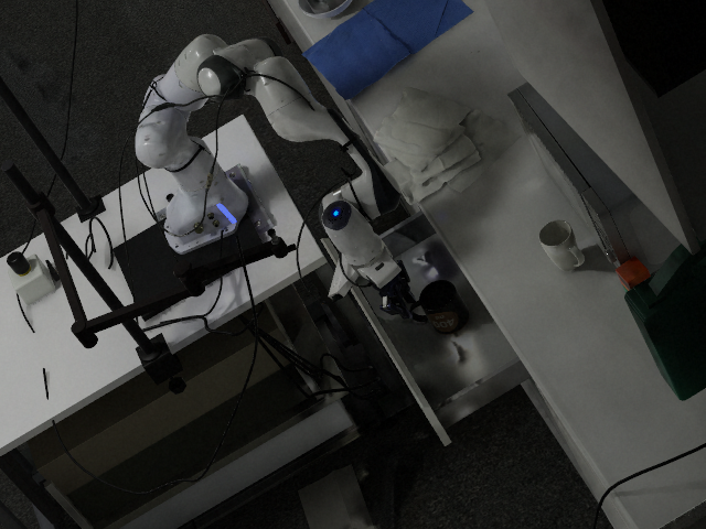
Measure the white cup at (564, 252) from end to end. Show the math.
True size: about 11.5 cm
Opposite edges: (549, 222), (573, 269)
Size in the image = sqrt((573 - 549)^2 + (269 - 222)^2) = 53 px
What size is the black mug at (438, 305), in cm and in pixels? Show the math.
True size: about 12.3 cm
Opposite edges: (421, 292), (465, 325)
Size in the image = sqrt((465 - 421)^2 + (325 - 292)^2) = 55 px
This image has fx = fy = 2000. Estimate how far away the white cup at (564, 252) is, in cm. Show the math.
Distance from the camera = focal length * true size / size in the image = 2000 * 11.5 / 53 = 434.0 cm
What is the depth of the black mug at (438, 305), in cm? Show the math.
Distance from the camera = focal length * true size / size in the image = 2000 * 12.3 / 55 = 447.3 cm
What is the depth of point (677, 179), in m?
3.351
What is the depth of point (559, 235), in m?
4.203
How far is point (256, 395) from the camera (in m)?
5.006
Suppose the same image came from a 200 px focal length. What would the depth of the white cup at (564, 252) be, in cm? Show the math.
Distance from the camera = focal length * true size / size in the image = 200 * 11.5 / 53 = 43.4 cm
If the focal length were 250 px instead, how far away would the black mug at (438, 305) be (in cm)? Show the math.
Distance from the camera = focal length * true size / size in the image = 250 * 12.3 / 55 = 55.9 cm
